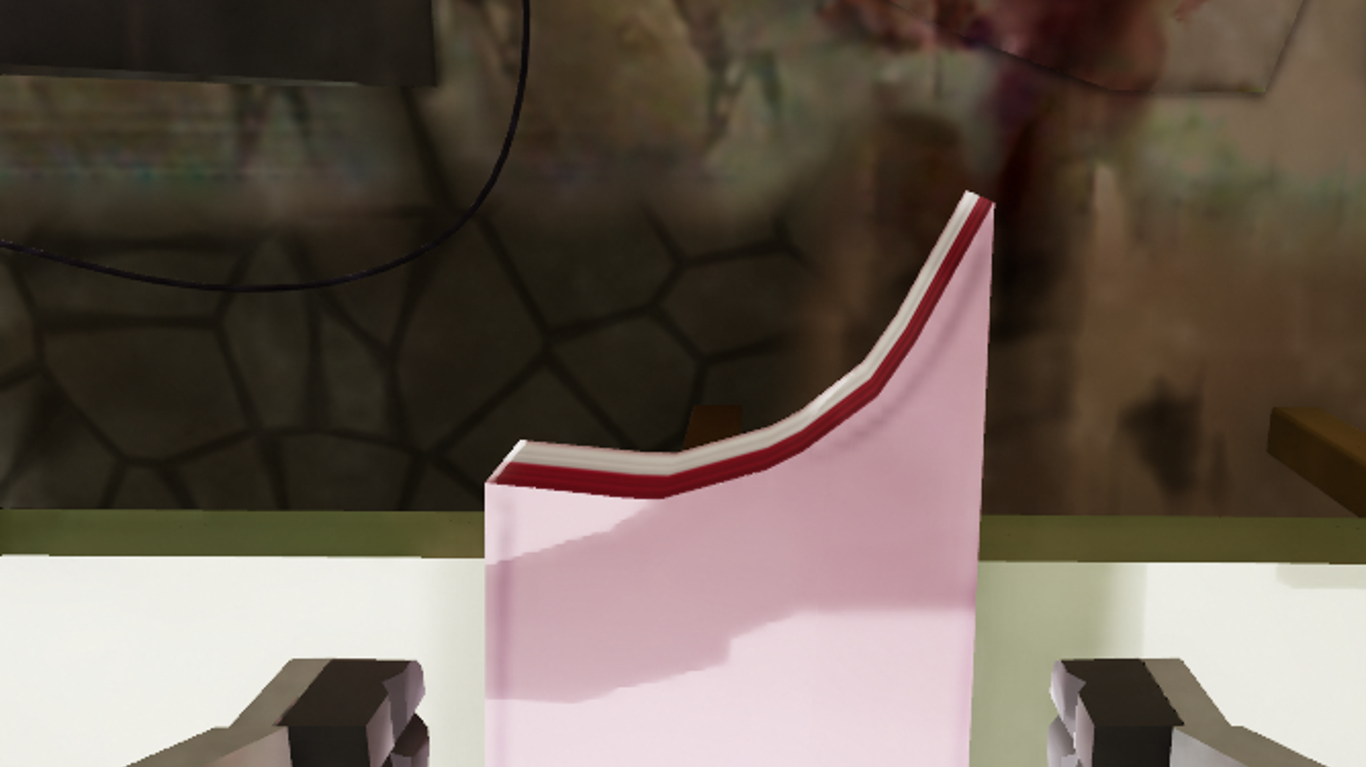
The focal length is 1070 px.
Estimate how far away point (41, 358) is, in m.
1.057
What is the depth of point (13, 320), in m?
1.048
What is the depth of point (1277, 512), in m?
1.106
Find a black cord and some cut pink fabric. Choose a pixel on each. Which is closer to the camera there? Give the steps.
Black cord: pixel (465, 217), depth: about 102.2 cm
Cut pink fabric: pixel (821, 551), depth: about 13.4 cm
Depths: 13.4 < 102.2
Answer: cut pink fabric
